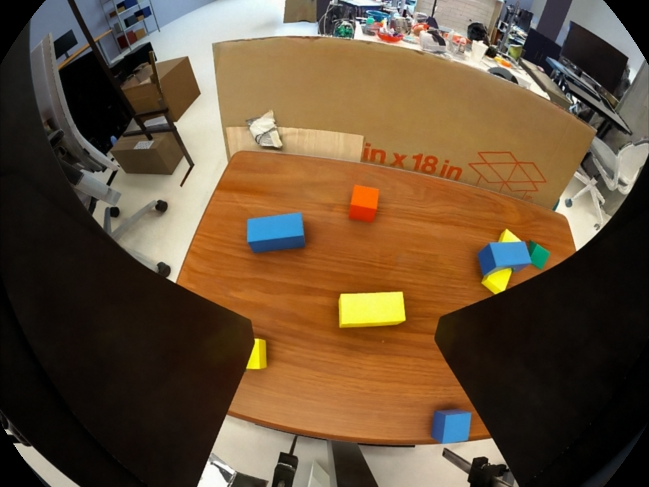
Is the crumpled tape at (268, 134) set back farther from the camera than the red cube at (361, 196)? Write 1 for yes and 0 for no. 1
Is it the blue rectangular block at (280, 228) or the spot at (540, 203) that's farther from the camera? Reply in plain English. It would be the spot at (540, 203).
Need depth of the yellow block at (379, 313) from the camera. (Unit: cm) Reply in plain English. Approximately 22.4 cm.
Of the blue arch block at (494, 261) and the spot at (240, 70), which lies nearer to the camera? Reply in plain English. Should be the blue arch block at (494, 261).
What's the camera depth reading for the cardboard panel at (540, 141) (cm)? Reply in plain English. 26.5 cm, roughly.
